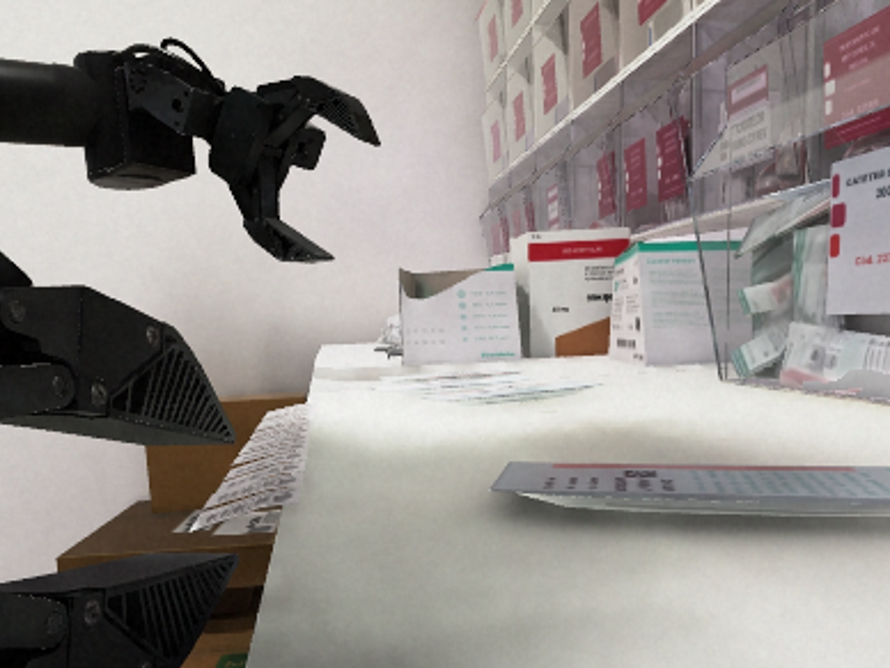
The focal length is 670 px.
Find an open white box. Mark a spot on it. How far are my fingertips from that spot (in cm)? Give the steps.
Where the fingertips would meet: at (193, 498), depth: about 19.3 cm
Open white box: at (450, 315), depth: about 81.6 cm
Ahead = object depth - fingertip depth = 81.6 - 19.3 = 62.3 cm
Right of the fingertips: about 7.5 cm
Down from the fingertips: about -14.3 cm
Total distance = sqrt(ahead^2 + right^2 + down^2) = sqrt(62.3^2 + 7.5^2 + (-14.3)^2) = 64.4 cm
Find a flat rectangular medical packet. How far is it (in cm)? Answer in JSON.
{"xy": [689, 480], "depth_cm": 18.9}
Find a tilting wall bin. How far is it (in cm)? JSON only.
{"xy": [650, 175], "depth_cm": 90.2}
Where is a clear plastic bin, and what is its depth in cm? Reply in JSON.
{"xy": [875, 203], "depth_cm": 33.4}
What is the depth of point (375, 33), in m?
1.71
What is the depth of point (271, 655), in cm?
11.7
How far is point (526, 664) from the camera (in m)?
0.11
